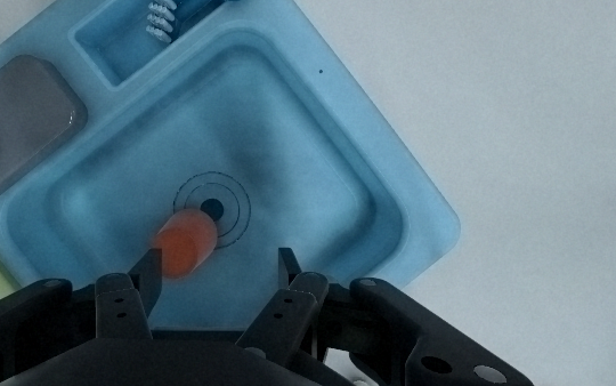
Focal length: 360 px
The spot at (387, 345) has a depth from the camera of 5.1 inches.
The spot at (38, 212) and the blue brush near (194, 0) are 7.1 inches apart.
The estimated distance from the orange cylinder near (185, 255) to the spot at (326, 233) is 4.4 inches.
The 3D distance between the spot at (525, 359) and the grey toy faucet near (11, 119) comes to 17.5 inches.
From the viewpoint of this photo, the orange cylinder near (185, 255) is 8.5 inches away.
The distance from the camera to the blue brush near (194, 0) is 7.3 inches.
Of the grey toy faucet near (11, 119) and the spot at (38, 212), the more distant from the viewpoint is the spot at (38, 212).
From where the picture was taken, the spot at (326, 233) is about 11.3 inches away.
